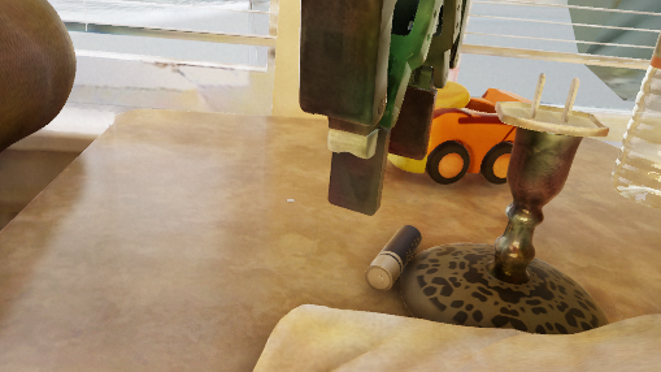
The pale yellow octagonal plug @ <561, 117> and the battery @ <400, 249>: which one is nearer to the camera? the pale yellow octagonal plug
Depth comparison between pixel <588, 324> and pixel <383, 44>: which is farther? pixel <588, 324>
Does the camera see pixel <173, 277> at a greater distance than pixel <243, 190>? nope
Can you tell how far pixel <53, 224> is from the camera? about 26.4 centimeters
